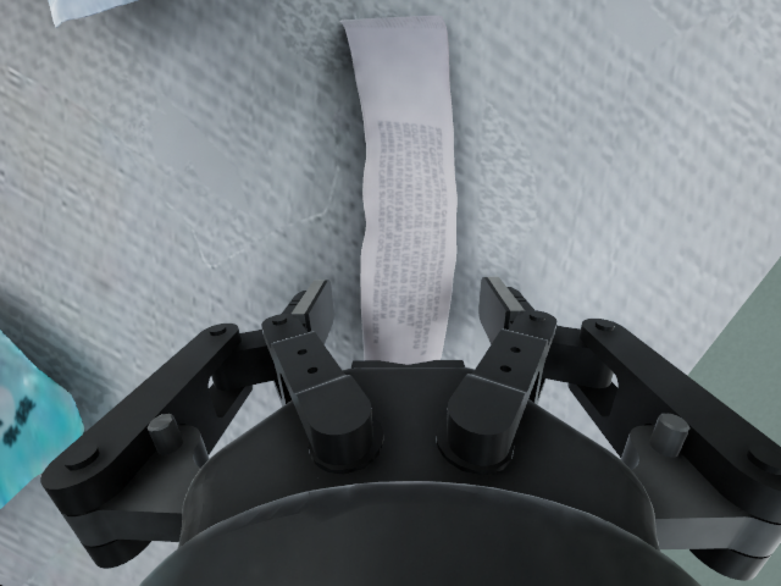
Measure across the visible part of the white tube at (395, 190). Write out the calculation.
Physical span ≈ 4.3 cm
Opposite edges: (362, 193), (456, 186)
Span in pixels = √((456 − 362)² + (193 − 186)²) = 94 px
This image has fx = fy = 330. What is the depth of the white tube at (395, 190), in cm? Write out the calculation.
Distance from the camera = focal length × physical span / span in pixels = 330 × 4.3 / 94 = 15.1 cm
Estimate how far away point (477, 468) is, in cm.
5.8
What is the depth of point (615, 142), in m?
0.156
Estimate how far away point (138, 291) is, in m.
0.177
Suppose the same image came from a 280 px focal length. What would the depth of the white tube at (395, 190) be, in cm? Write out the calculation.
Distance from the camera = focal length × physical span / span in pixels = 280 × 4.3 / 94 = 12.8 cm
